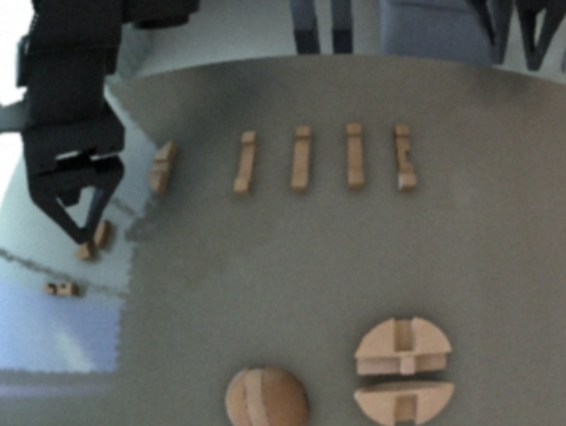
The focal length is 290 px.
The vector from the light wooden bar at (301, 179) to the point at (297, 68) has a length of 14.3 centimeters.
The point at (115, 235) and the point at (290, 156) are 18.0 centimeters apart.
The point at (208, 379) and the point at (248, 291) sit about 7.3 centimeters from each other.
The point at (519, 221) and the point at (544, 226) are 2.7 centimeters apart.
